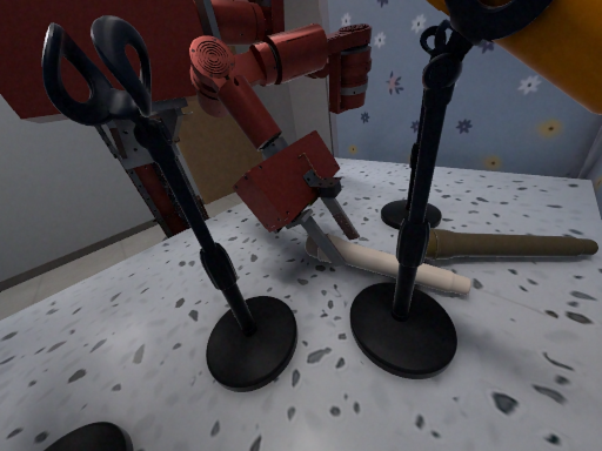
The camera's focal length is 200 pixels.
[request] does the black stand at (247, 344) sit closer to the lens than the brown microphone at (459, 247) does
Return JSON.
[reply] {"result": true}
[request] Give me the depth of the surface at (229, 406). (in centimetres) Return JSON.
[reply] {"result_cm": 20.7}
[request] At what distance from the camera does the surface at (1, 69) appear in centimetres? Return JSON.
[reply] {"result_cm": 26.1}
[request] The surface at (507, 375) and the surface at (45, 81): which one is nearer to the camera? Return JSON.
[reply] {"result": "surface at (45, 81)"}
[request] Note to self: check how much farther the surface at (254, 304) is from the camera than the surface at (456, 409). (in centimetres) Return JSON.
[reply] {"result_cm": 10.6}
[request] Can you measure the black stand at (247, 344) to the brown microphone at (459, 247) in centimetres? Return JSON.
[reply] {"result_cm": 31.6}
